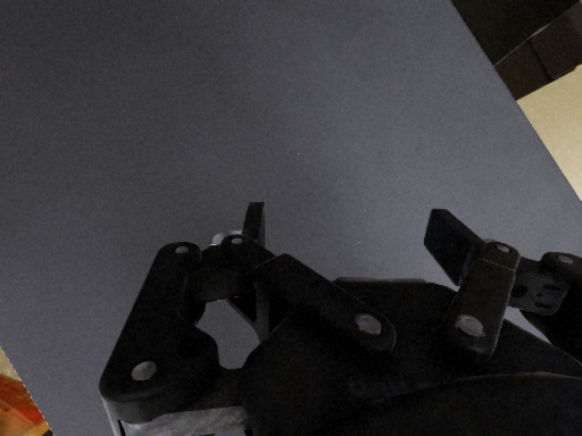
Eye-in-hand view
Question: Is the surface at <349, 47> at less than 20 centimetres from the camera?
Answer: No

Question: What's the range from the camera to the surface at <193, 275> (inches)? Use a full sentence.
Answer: The range from the camera to the surface at <193, 275> is 4.1 inches.

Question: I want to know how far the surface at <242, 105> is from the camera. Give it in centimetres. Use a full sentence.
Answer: Measured from the camera, the surface at <242, 105> is 34.8 centimetres away.

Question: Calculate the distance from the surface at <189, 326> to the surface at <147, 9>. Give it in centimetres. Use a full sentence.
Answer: The distance of the surface at <189, 326> from the surface at <147, 9> is about 41.4 centimetres.

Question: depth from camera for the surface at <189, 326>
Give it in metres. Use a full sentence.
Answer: In this image, the depth of the surface at <189, 326> is roughly 0.074 metres.

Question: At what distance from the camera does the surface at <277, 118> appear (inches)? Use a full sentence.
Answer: From the lens, the surface at <277, 118> is about 13.5 inches away.

